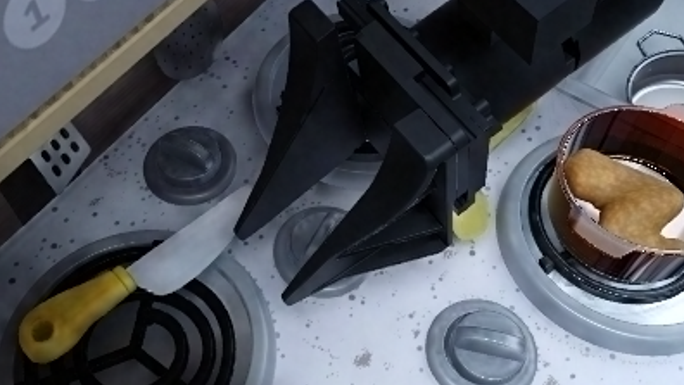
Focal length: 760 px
extra depth of pixel (671, 69) over the stove knob located at (491, 337) (centimetres): 19.6
pixel (318, 218) camera depth (centimetres): 40.6
estimated 3D distance, the yellow handled knife located at (38, 334) to the stove knob located at (491, 337) (centimetres): 21.1
the hanging slotted spatula located at (82, 152) distance to camera (centimetres): 39.2
the yellow handled knife located at (38, 334) depth value (centimetres): 35.0
pixel (66, 63) or pixel (619, 171) farther away: pixel (619, 171)
